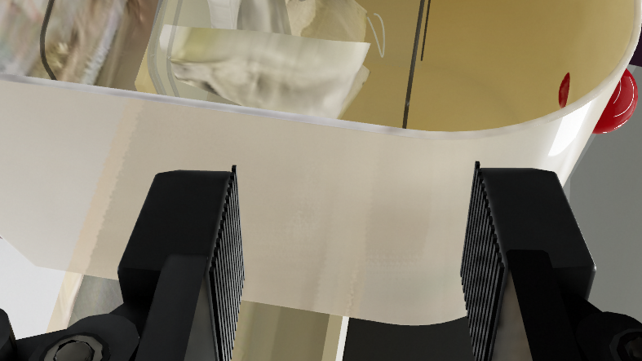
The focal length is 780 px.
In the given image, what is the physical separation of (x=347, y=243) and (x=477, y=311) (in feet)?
0.478

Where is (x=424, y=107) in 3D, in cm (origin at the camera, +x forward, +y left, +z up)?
(34.3, -4.6, 3.2)

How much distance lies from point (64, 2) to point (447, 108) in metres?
0.186

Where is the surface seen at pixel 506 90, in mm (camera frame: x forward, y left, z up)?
(337, -81, 39)

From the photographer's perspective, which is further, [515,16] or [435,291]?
[515,16]

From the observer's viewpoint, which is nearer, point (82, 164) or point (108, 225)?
point (82, 164)

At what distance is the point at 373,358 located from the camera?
184.4cm

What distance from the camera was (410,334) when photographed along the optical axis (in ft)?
6.122

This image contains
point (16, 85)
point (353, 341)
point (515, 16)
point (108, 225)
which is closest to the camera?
point (16, 85)

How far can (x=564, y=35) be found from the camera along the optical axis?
26.8 cm

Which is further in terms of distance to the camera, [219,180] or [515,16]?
[515,16]

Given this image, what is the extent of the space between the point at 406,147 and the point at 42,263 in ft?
0.635

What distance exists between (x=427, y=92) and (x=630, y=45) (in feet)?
0.579

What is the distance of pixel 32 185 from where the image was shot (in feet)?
0.758

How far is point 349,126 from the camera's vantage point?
6.50 inches

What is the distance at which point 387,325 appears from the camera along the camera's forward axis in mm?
1878

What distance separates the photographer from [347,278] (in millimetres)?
258

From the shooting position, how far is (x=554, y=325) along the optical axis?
6.5cm

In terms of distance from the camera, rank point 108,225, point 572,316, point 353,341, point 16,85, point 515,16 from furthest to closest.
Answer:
point 353,341
point 515,16
point 108,225
point 16,85
point 572,316

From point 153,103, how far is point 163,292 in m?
0.108

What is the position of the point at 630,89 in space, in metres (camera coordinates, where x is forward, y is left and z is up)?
(0.242, -0.098, 0.029)

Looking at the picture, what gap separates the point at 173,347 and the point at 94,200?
17.8 cm

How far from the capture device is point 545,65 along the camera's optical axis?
0.965ft
